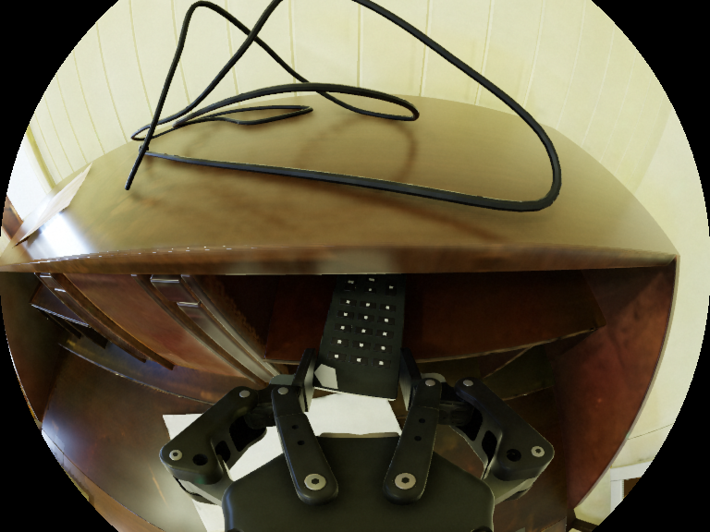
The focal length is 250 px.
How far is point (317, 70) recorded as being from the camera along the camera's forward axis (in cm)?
24.3

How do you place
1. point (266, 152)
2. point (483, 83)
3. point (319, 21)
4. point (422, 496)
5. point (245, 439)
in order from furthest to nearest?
point (319, 21) → point (266, 152) → point (245, 439) → point (483, 83) → point (422, 496)

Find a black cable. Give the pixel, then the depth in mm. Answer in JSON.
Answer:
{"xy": [275, 89], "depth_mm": 82}

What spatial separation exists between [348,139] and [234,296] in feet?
0.36

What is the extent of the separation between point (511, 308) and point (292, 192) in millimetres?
201

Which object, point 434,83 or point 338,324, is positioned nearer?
point 338,324

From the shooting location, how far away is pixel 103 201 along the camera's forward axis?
0.11m

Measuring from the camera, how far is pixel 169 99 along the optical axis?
0.24 meters

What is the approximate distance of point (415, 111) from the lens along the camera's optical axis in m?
0.12

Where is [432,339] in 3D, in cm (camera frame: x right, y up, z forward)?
(5.8, -5.5, 17.3)

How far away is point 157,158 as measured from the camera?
14.5cm

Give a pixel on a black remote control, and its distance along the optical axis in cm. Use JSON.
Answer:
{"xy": [361, 300], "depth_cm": 16.6}

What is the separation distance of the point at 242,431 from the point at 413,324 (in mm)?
139

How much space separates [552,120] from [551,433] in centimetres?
47.6

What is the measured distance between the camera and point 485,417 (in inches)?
3.04

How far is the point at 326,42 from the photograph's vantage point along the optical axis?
21.3 centimetres

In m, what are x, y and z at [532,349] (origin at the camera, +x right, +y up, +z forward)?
(0.254, -0.119, 0.272)

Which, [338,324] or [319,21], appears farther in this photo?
[319,21]

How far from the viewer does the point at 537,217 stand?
0.09m
